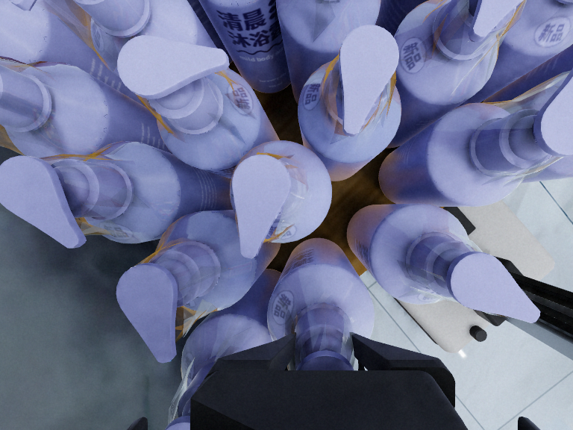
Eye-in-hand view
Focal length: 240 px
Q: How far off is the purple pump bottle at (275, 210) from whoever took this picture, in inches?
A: The purple pump bottle at (275, 210) sits about 4.8 in away.
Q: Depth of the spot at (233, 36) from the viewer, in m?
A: About 0.227 m.
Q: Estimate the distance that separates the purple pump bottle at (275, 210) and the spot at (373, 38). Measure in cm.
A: Straight line: 9.8 cm.
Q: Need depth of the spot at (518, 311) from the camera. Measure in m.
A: Its depth is about 0.108 m.
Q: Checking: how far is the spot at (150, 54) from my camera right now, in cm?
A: 12.8 cm.
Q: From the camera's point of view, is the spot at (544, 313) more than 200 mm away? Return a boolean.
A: true
